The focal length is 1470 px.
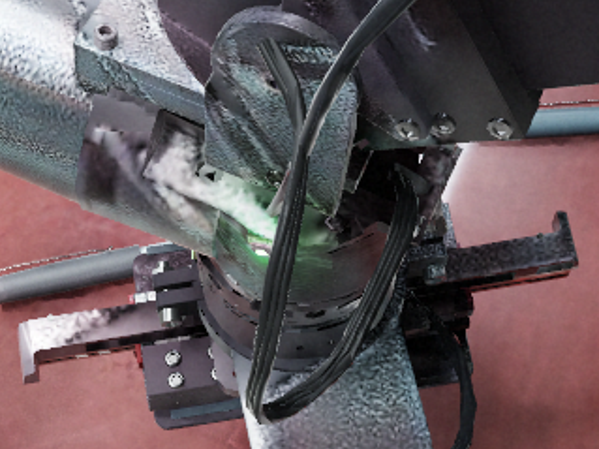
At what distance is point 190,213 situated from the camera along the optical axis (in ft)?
1.130

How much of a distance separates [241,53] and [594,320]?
1.001 feet

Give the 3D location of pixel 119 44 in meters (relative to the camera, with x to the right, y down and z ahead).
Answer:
(-0.040, -0.040, 0.328)

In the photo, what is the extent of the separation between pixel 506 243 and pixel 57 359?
5.62 inches

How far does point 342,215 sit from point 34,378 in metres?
0.143

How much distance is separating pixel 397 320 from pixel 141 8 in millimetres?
134

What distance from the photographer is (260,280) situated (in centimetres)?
36.4

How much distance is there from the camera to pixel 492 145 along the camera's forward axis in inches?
24.02

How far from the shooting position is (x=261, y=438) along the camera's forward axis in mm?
413

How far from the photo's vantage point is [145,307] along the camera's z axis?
444 millimetres

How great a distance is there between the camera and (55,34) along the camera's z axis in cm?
34.2

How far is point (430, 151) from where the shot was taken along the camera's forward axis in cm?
34.6

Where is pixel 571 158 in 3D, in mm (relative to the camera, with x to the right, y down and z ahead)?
(111, -27, 605)

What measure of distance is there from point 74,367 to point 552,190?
204 mm

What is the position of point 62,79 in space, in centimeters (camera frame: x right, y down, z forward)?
(-5.5, -3.3, 34.1)

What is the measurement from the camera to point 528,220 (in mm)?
587

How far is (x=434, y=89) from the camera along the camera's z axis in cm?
28.7
